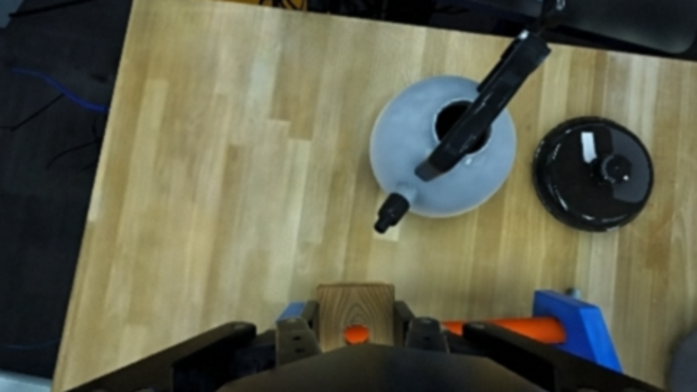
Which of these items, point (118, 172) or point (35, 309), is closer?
point (118, 172)

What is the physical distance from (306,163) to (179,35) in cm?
21.2

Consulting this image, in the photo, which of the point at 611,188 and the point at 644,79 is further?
the point at 644,79

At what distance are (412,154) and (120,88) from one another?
0.341m

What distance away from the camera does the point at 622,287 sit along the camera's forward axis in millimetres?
309

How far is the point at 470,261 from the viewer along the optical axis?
31.5 cm

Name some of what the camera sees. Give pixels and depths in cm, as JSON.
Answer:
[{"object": "grey kettle", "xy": [442, 159], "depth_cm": 19.1}, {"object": "black pot lid", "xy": [583, 170], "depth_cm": 30.2}]

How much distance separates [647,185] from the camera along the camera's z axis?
30.0cm

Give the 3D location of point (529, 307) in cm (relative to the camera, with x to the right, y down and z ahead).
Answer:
(18.9, 11.6, 31.0)

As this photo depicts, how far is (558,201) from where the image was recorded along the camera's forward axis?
304 millimetres

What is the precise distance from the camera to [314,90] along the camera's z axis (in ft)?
1.097

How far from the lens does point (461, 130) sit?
184 mm

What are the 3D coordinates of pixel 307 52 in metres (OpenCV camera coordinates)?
(-0.047, -0.163, 0.338)

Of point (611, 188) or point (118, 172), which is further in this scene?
point (118, 172)

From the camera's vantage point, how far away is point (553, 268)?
31.2 centimetres

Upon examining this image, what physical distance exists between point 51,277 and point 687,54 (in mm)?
2482

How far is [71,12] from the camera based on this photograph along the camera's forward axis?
117.3 centimetres

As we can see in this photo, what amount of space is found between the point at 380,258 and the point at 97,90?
138.4 cm
